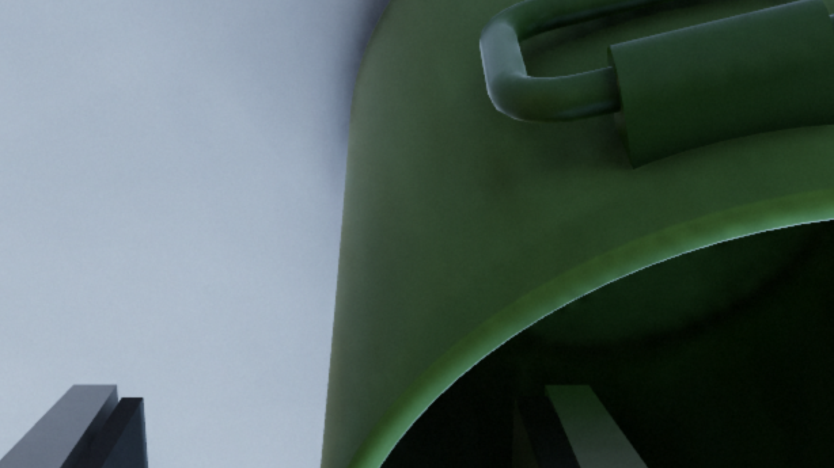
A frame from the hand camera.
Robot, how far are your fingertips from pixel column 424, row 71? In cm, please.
The distance separating pixel column 424, row 71 from the fingertips is 4.1 cm.
